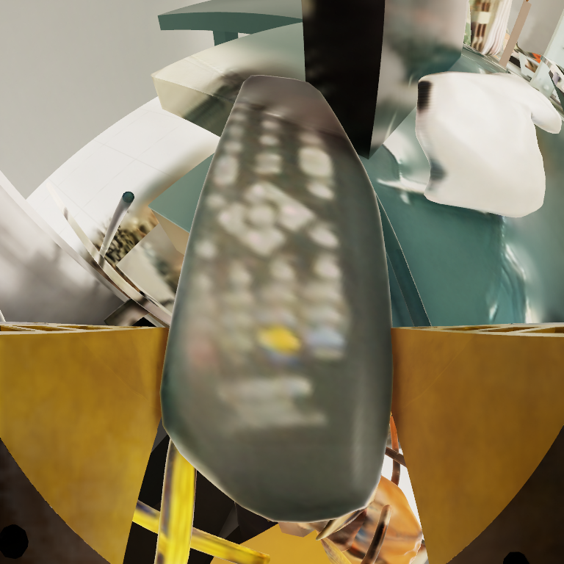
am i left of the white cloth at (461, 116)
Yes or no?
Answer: yes
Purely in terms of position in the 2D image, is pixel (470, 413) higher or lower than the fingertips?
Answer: lower
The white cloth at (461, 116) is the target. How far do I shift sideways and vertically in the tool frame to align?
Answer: right by 9.3 centimeters and up by 9.4 centimeters
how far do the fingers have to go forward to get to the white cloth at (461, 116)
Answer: 5.3 centimeters
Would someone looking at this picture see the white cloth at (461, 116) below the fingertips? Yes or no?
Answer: no
